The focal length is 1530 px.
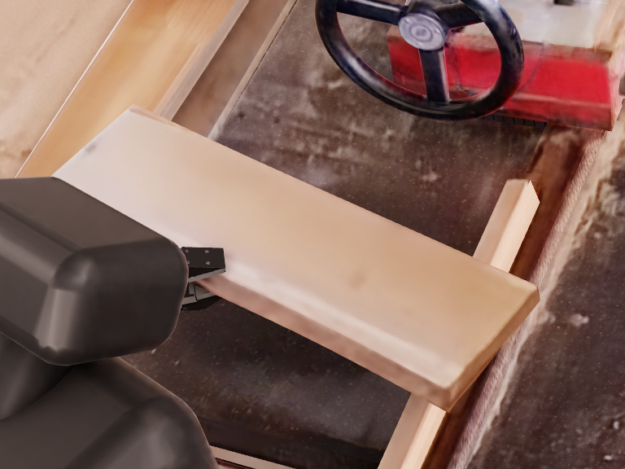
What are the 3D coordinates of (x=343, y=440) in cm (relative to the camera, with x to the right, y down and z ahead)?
(3.0, 20.1, 149.4)

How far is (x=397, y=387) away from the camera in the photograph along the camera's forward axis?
4.980 ft

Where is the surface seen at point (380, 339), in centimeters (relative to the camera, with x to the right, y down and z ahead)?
(6.1, 9.3, 135.9)

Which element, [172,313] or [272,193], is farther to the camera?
[272,193]

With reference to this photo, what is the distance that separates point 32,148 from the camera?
1890 mm

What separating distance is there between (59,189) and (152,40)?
0.941 metres

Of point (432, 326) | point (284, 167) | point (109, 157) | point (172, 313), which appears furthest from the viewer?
point (284, 167)

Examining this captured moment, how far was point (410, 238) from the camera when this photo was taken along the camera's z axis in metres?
1.432

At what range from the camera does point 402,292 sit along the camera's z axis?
4.559 ft

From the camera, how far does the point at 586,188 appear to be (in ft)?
5.318

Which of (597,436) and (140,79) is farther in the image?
(140,79)

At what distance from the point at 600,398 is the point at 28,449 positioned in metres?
0.687

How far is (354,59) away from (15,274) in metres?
0.779

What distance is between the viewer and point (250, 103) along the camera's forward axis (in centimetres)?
184.0

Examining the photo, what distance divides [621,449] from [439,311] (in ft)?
0.720

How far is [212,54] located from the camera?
6.177ft

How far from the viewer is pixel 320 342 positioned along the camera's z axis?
139.6 centimetres
